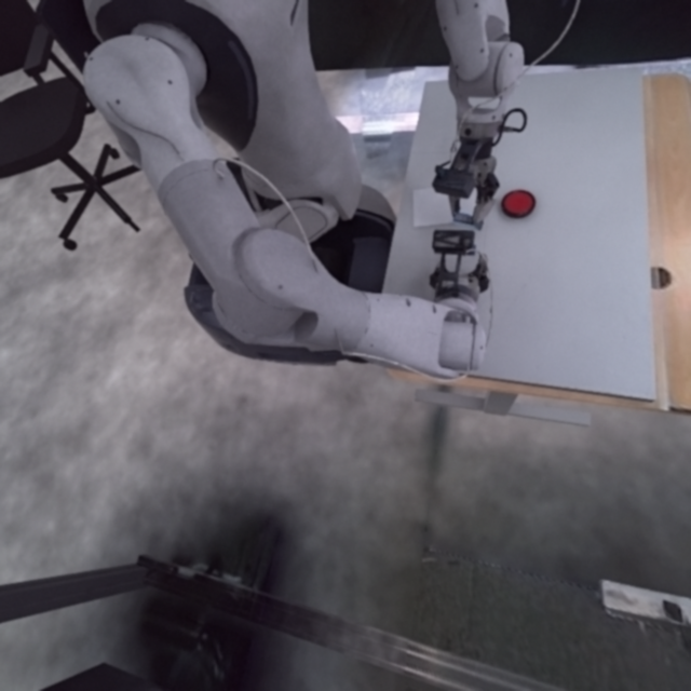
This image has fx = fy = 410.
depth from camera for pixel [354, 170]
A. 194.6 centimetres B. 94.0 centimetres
B
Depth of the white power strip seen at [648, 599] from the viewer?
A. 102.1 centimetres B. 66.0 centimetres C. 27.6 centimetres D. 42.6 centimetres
A
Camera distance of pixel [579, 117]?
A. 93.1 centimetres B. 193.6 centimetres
A
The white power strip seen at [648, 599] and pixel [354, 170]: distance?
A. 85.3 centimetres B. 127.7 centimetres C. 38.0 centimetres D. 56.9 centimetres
B
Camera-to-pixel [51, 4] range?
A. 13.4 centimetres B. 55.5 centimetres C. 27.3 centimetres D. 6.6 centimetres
B
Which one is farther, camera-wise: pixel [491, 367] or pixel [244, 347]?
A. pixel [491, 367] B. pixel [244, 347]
B
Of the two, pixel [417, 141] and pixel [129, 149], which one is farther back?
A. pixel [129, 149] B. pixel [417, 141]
B
